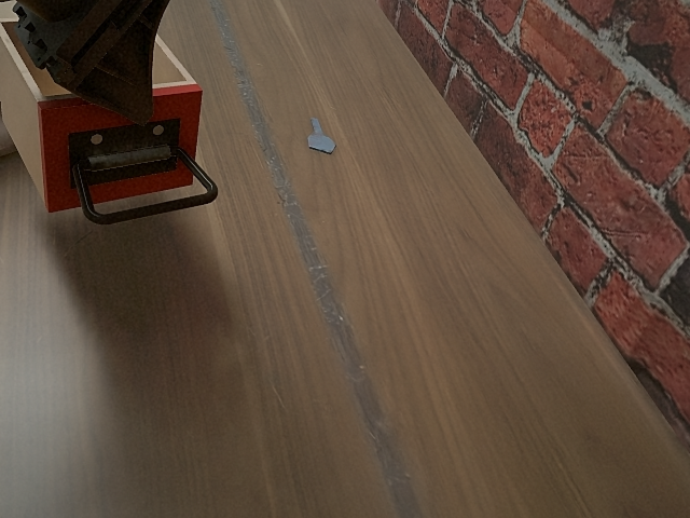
Let me know the depth of the point at x=396, y=452. [inches] Return JSON. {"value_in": 19.9}
Is distance camera to the point at x=262, y=214 smaller than 20 inches? Return JSON. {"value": false}
Could you figure out which of the point at x=559, y=392 and the point at x=334, y=83 is farther away? Return JSON. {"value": "point at x=334, y=83"}
is the point at x=680, y=79 more distant from the lens than the point at x=419, y=18
Return JSON. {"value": false}
What's the distance to the point at x=427, y=351 from the camera position (inches)? Return JSON. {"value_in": 23.1}
